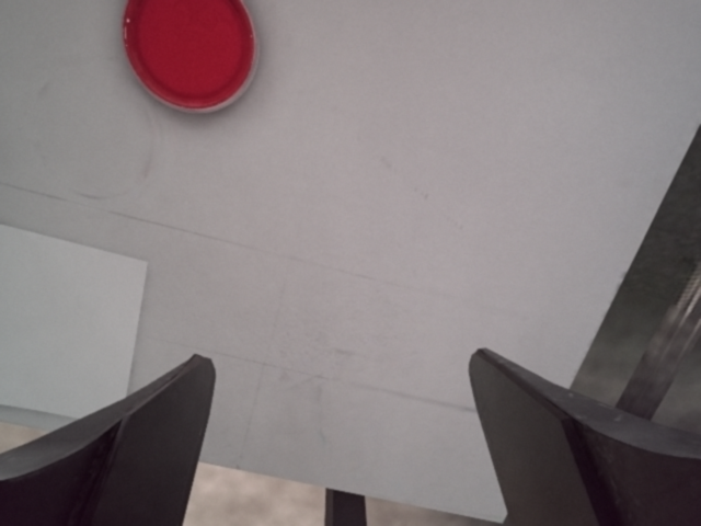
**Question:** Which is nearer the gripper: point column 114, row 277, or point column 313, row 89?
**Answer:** point column 313, row 89

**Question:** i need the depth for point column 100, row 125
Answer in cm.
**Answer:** 29.0

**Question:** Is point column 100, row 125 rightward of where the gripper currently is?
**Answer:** No

